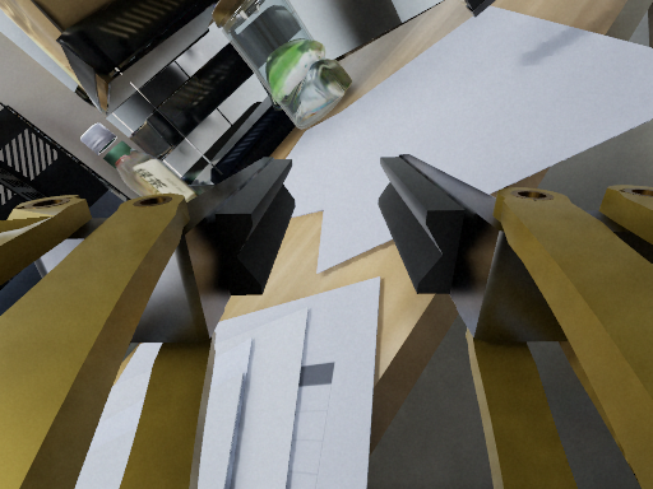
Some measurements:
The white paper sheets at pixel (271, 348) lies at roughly 18.4 cm from the camera.
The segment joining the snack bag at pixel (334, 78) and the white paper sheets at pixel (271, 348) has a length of 41.3 cm.
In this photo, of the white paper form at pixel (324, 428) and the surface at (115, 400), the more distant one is the surface at (115, 400).
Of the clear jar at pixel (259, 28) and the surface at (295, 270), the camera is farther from the clear jar at pixel (259, 28).
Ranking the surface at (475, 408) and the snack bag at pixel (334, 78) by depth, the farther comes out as the surface at (475, 408).
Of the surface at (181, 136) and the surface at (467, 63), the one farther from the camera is the surface at (181, 136).
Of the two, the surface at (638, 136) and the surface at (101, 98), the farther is the surface at (638, 136).
